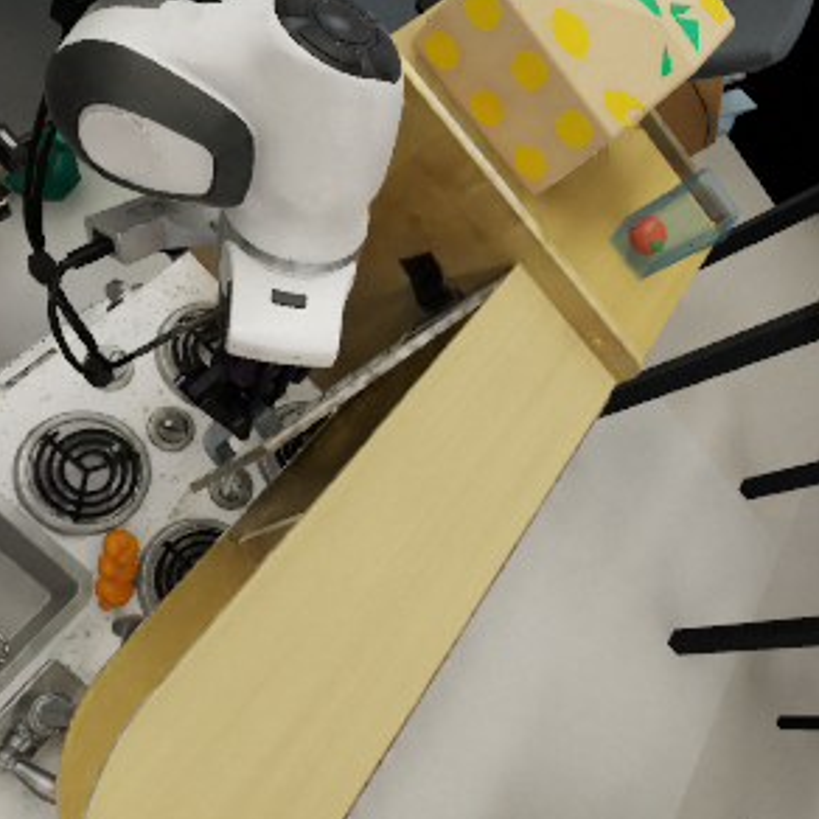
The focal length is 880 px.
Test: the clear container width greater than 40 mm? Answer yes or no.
Yes
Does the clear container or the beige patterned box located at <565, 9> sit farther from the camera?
The clear container
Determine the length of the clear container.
Roughly 121 mm
